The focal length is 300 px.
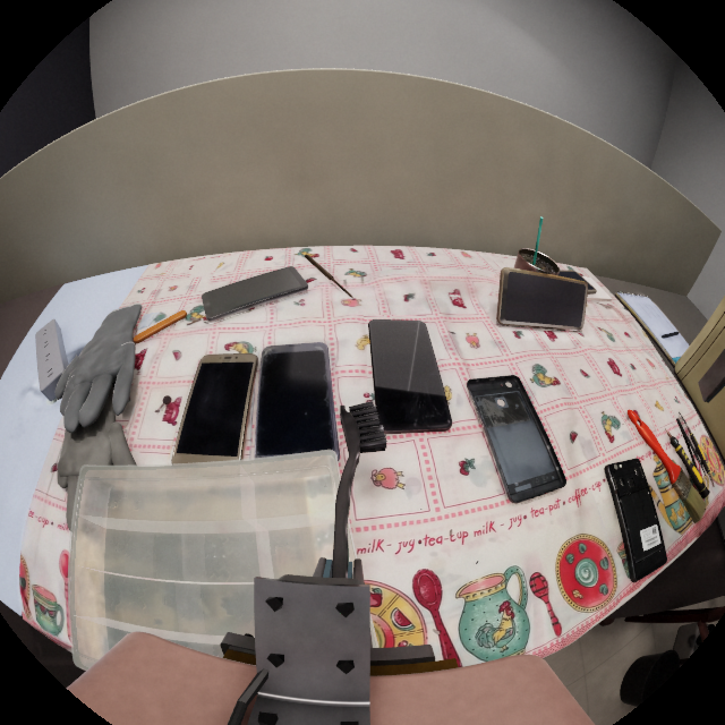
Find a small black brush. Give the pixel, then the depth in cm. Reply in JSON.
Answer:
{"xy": [364, 421], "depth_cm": 20.7}

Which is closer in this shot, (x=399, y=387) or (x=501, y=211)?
(x=399, y=387)

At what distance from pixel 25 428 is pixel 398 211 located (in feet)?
2.36

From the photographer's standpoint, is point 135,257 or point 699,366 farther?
point 135,257

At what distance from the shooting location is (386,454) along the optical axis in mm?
270

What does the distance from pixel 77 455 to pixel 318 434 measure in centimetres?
27.1

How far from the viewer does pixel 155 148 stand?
1.121 ft

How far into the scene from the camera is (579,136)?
37.3 centimetres

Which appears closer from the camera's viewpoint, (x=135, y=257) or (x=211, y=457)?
(x=211, y=457)

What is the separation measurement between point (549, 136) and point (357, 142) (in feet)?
1.22

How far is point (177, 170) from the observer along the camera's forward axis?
1.258ft

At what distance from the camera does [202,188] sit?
421 millimetres

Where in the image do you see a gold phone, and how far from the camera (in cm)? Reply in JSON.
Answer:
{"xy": [201, 427], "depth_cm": 26.9}

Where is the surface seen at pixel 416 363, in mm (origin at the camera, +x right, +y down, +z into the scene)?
(62, 1, 345)

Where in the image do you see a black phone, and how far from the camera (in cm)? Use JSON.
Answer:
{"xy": [400, 400], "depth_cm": 30.9}

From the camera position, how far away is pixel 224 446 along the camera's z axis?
0.26m

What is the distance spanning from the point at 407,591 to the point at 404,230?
0.56 metres

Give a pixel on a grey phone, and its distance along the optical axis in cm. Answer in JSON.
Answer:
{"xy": [283, 288], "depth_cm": 42.8}

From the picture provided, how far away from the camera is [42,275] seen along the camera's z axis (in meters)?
0.43

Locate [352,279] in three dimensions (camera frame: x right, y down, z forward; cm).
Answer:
(-1.5, -12.9, 45.8)

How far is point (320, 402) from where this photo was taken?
302 mm
